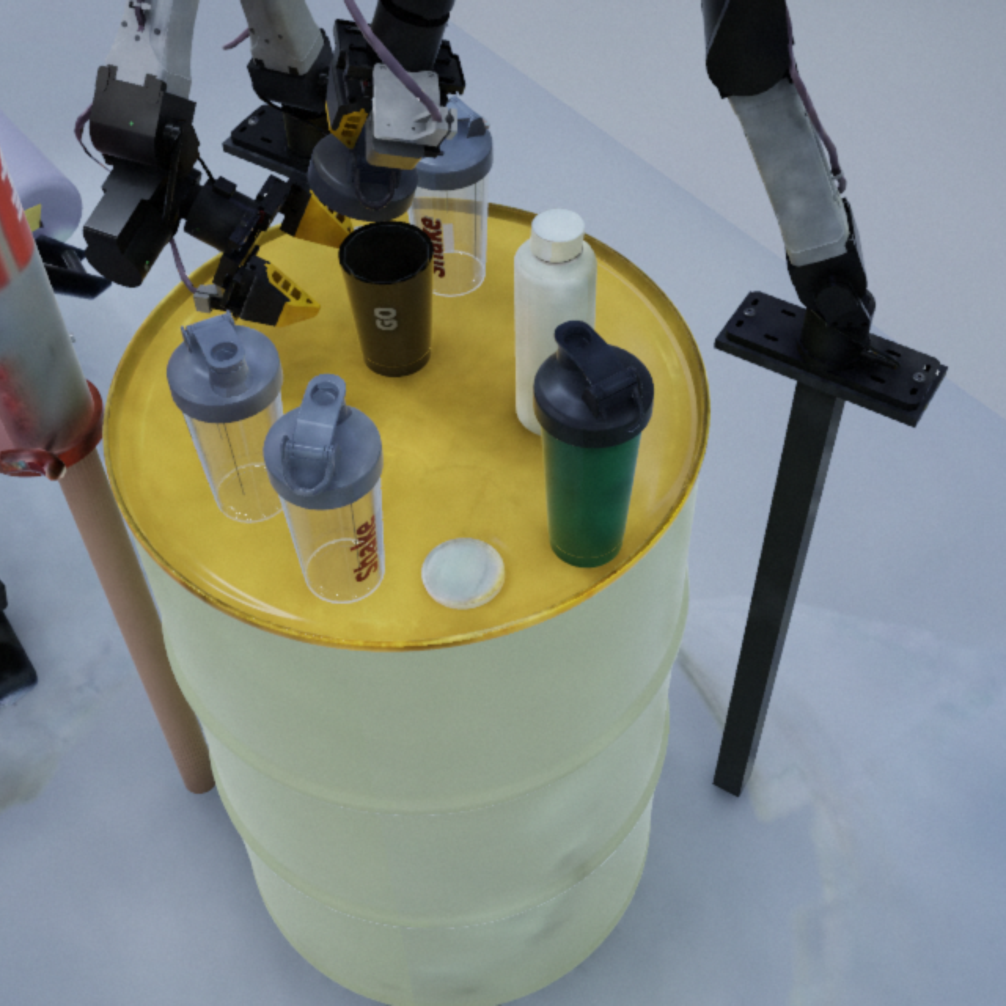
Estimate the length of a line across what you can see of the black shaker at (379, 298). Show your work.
Physical size ≈ 7.7 cm
Endpoints: (349, 298), (431, 298)
Apparent size = 431 - 349 = 82 px
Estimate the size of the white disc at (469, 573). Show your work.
Physical size ≈ 7.2 cm
Endpoints: (421, 573), (504, 573)
Apparent size = 504 - 421 = 83 px
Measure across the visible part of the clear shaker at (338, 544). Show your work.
Physical size ≈ 7.2 cm
Endpoints: (297, 552), (383, 537)
Apparent size = √((383 - 297)² + (552 - 537)²) = 87 px
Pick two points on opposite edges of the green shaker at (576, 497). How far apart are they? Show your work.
Physical size ≈ 7.1 cm
Endpoints: (545, 495), (630, 501)
Apparent size = √((630 - 545)² + (501 - 495)²) = 85 px
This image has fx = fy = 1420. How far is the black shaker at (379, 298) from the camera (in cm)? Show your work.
Distance = focal length × physical size / apparent size = 1420 × 7.7 / 82 = 133.3 cm
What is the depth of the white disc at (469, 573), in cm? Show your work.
Distance = focal length × physical size / apparent size = 1420 × 7.2 / 83 = 123.2 cm
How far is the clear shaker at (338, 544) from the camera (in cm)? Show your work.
Distance = focal length × physical size / apparent size = 1420 × 7.2 / 87 = 117.5 cm
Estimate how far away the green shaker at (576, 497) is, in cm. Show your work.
Distance = focal length × physical size / apparent size = 1420 × 7.1 / 85 = 118.6 cm
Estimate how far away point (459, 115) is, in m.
1.323
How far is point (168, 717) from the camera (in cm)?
190.4
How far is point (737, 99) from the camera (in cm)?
112.6
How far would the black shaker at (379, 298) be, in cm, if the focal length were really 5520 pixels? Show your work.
Distance = focal length × physical size / apparent size = 5520 × 7.7 / 82 = 518.3 cm
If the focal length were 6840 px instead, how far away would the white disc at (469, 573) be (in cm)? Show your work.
Distance = focal length × physical size / apparent size = 6840 × 7.2 / 83 = 593.3 cm
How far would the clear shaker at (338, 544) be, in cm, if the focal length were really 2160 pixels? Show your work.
Distance = focal length × physical size / apparent size = 2160 × 7.2 / 87 = 178.8 cm
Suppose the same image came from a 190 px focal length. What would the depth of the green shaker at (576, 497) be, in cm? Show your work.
Distance = focal length × physical size / apparent size = 190 × 7.1 / 85 = 15.9 cm
